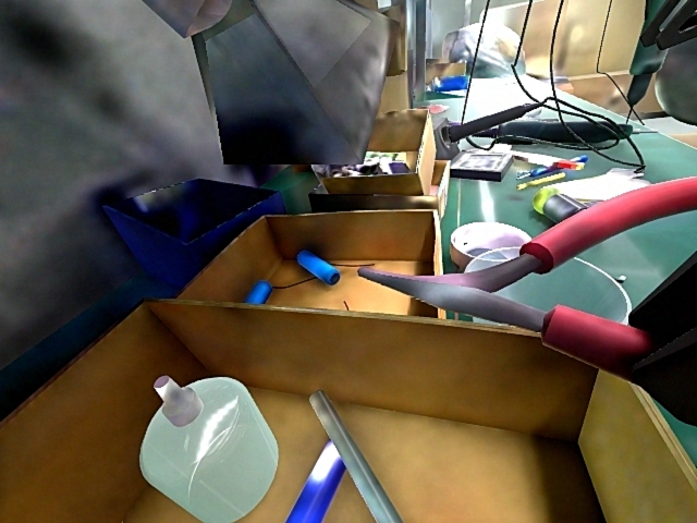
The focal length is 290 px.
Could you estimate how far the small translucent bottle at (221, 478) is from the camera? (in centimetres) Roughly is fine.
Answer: 11
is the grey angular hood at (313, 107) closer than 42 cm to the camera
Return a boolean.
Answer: True
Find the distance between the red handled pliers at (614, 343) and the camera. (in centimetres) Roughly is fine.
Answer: 7
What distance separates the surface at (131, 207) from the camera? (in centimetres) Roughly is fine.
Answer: 30
